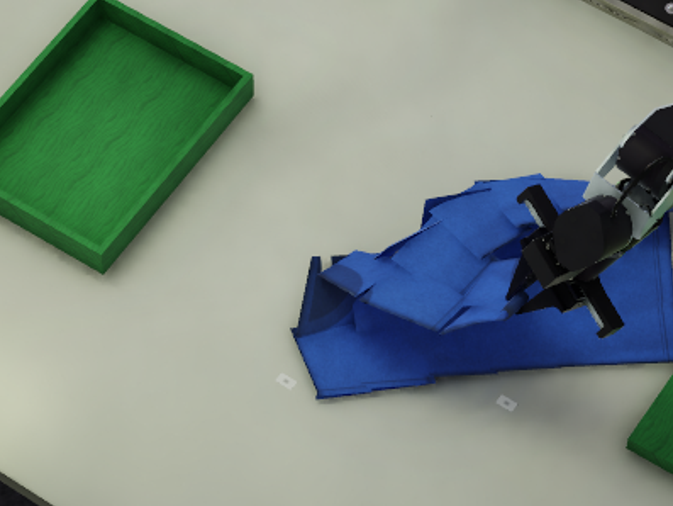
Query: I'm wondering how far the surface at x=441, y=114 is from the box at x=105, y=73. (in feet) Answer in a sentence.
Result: The straight-line distance between the box at x=105, y=73 and the surface at x=441, y=114 is 1.2 feet.
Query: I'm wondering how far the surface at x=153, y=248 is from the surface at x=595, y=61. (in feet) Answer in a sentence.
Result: The straight-line distance between the surface at x=595, y=61 and the surface at x=153, y=248 is 1.8 feet.
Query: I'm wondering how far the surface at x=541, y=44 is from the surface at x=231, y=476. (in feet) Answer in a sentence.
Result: The straight-line distance between the surface at x=231, y=476 and the surface at x=541, y=44 is 2.1 feet.
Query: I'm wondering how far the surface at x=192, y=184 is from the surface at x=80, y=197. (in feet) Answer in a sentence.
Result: The straight-line distance between the surface at x=80, y=197 and the surface at x=192, y=184 is 0.4 feet.
